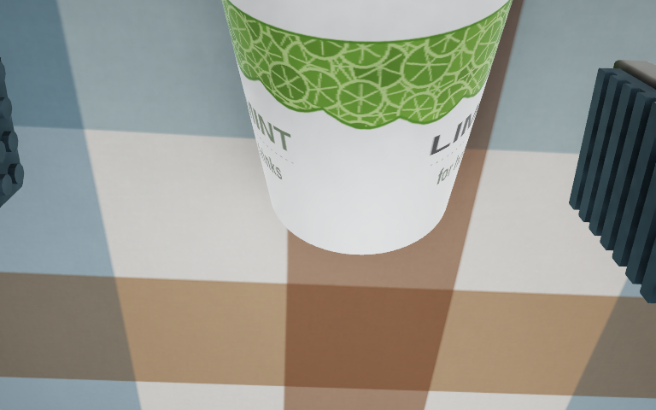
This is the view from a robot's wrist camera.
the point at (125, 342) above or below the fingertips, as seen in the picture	Below.
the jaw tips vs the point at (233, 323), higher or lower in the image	Higher.
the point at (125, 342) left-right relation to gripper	Left.
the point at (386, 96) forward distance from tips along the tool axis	0.015 m.
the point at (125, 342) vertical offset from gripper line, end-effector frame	0.134 m down.
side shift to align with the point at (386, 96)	0.015 m to the right.
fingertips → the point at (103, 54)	0.101 m.
